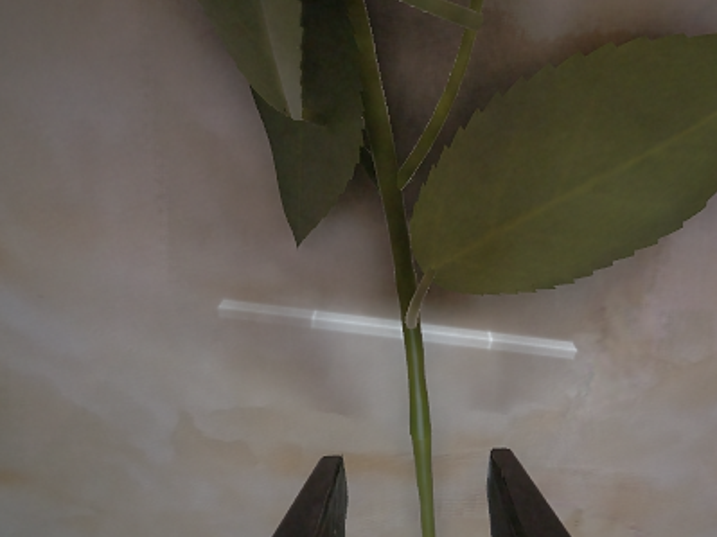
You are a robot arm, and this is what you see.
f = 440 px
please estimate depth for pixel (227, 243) About 9.1 centimetres
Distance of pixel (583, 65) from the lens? About 5.3 centimetres
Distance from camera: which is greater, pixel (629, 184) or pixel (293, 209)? Pixel (293, 209)
